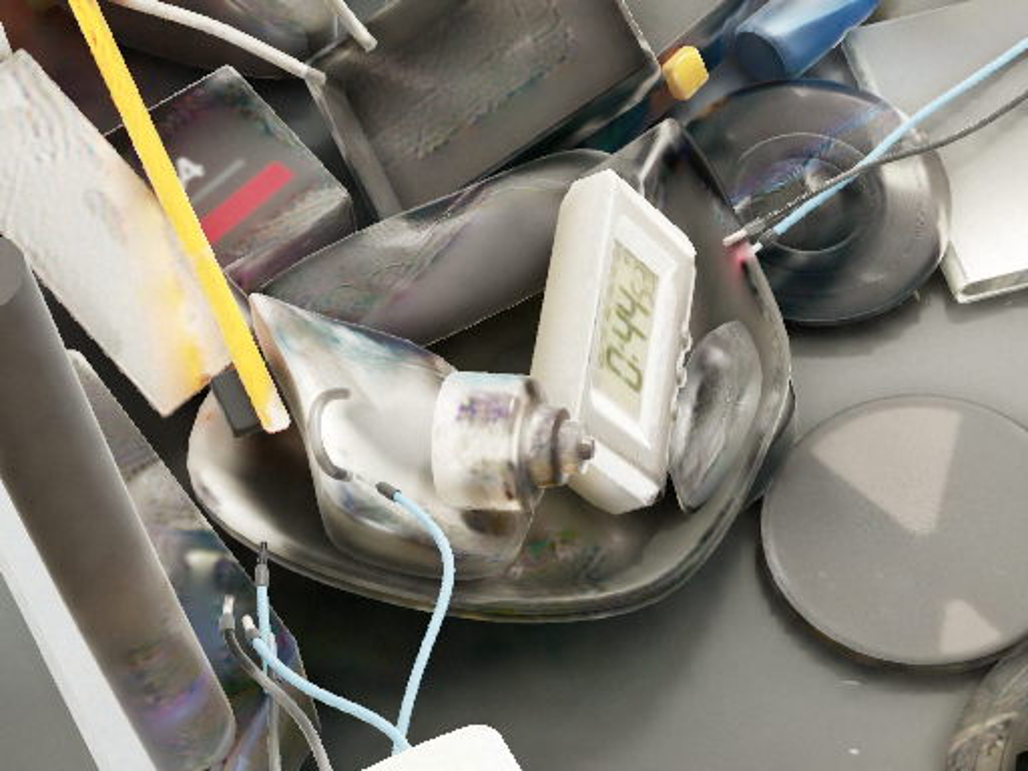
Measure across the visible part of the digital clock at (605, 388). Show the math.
Physical size ≈ 10.7 cm
Edge pixels: (586, 499), (640, 195)
Size in the image = sqrt((640 - 586)^2 + (499 - 195)^2) = 309 px
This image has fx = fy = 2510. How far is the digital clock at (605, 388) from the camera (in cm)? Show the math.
Distance from the camera = focal length * physical size / size in the image = 2510 * 10.7 / 309 = 86.9 cm
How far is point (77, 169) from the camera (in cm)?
84.5
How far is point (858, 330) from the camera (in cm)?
87.8
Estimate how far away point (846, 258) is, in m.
0.883
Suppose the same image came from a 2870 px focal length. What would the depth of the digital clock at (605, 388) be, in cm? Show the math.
Distance from the camera = focal length * physical size / size in the image = 2870 * 10.7 / 309 = 99.4 cm
